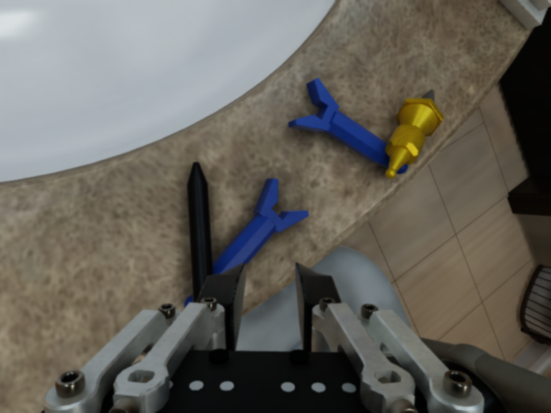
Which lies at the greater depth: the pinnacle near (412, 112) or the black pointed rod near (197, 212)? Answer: The more distant is the pinnacle.
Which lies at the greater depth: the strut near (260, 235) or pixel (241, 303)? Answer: The more distant is the strut near (260, 235).
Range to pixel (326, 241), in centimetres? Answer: 28.5 centimetres, roughly.
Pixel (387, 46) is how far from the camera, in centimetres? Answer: About 29.7 centimetres.
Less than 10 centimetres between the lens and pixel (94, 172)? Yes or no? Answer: no
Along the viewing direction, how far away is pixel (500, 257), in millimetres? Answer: Its depth is about 1499 millimetres.
